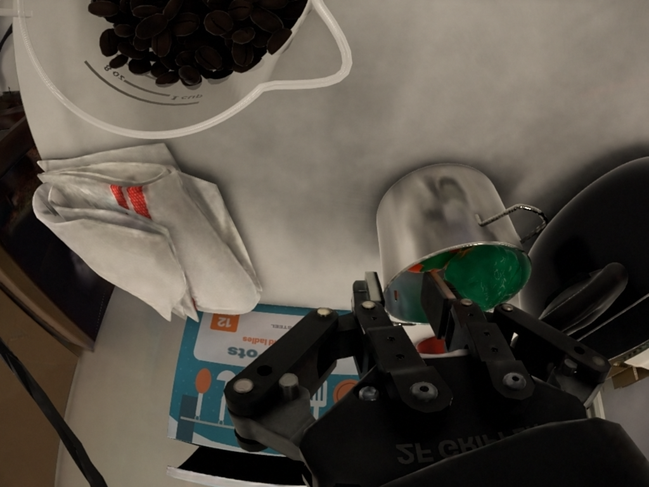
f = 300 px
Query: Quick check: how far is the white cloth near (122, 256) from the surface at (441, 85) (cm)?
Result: Around 22.2 cm, point to point.
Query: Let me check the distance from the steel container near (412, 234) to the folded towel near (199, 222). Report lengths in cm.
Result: They're about 14.0 cm apart.
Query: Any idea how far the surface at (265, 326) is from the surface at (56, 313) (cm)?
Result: approx 53.6 cm
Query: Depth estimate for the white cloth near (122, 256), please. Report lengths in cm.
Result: Somewhere near 17.4 cm.
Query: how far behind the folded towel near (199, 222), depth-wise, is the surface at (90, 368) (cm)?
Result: About 42.4 cm further away.
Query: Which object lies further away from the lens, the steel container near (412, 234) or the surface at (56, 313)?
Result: The surface at (56, 313) is the farther one.
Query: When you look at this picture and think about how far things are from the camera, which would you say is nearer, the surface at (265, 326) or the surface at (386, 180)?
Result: The surface at (386, 180) sits closer.
